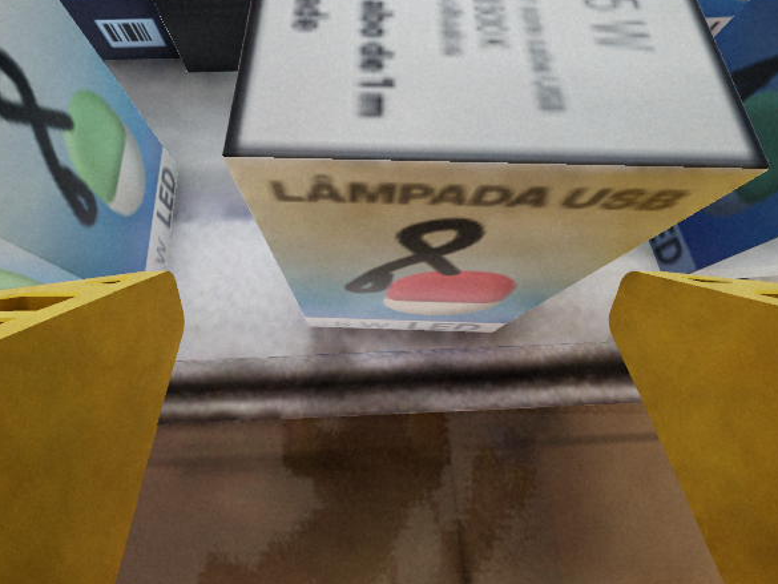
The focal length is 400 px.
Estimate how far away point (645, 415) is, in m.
0.209
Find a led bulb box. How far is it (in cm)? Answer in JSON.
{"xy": [390, 177], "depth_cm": 4.7}
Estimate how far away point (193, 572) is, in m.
0.186
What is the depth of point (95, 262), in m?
0.100
